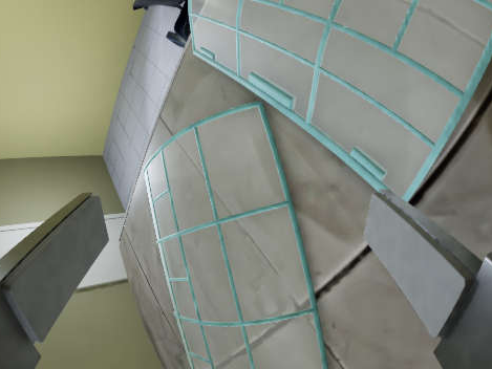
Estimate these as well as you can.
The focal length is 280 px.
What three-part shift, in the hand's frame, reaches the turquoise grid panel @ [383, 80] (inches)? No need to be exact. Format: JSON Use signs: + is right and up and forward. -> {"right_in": 3, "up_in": 2, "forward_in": 3}
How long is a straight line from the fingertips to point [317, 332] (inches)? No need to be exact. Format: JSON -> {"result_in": 8}
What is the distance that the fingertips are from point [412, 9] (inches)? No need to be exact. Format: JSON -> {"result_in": 6}
